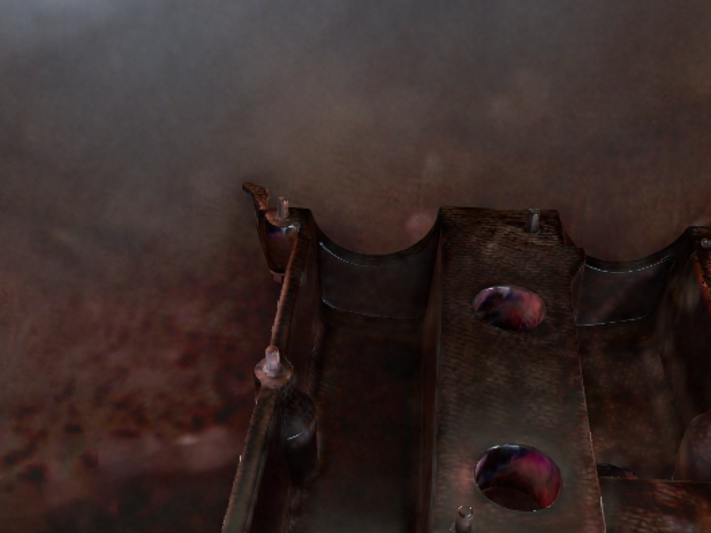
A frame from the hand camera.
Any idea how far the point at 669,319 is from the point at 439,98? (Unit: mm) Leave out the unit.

162

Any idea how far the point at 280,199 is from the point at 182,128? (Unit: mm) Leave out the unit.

68

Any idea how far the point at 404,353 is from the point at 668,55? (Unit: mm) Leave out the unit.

196

